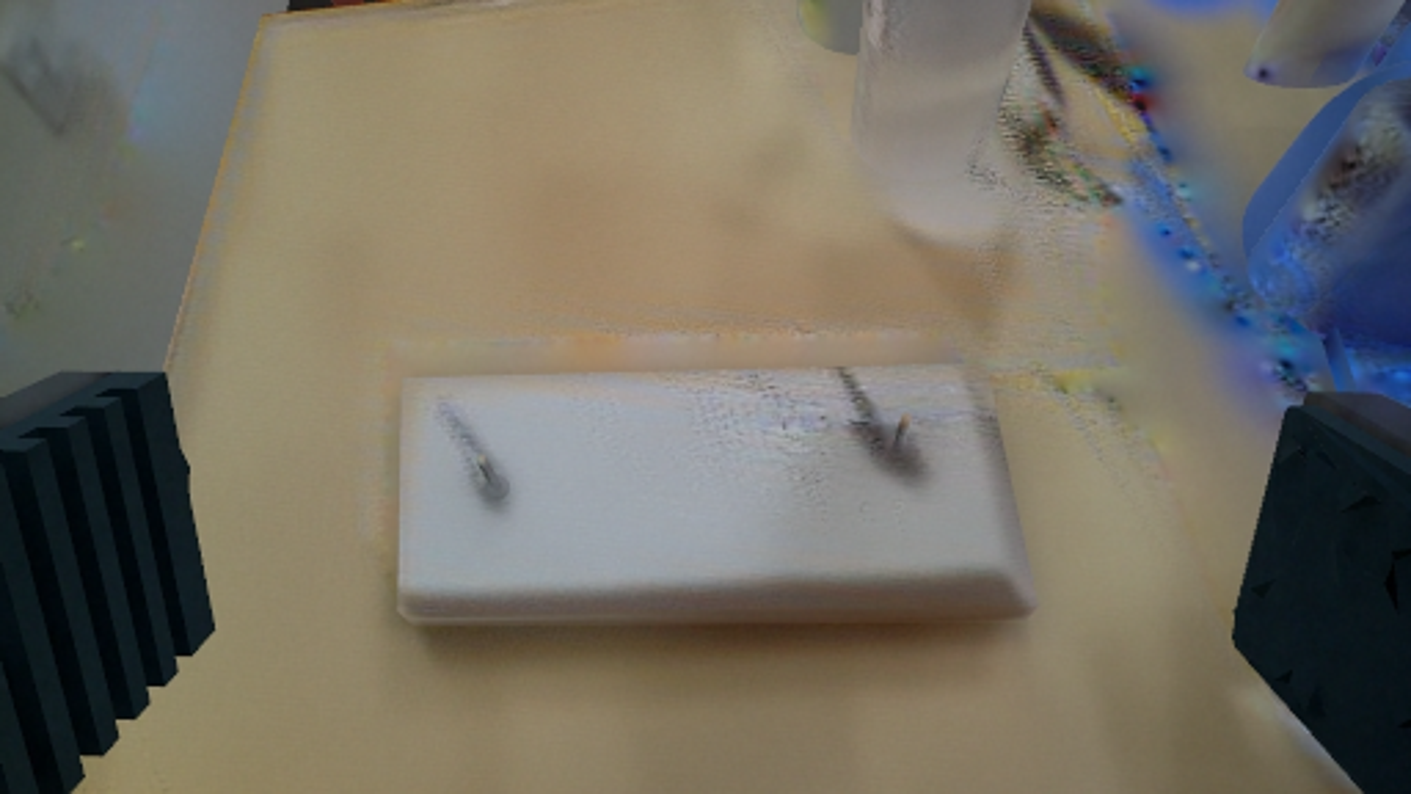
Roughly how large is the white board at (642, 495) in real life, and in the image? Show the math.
Actual size: about 21.7 cm
Edge pixels: (400, 497), (1013, 493)
Size in the image = sqrt((1013 - 400)^2 + (497 - 493)^2) = 613 px
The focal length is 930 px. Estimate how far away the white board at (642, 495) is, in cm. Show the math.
Distance from the camera = focal length * actual size / size in the image = 930 * 21.7 / 613 = 32.9 cm
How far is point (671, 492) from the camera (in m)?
0.330
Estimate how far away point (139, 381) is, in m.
0.072
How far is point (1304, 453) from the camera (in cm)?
7.1
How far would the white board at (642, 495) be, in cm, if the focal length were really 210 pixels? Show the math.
Distance from the camera = focal length * actual size / size in the image = 210 * 21.7 / 613 = 7.4 cm
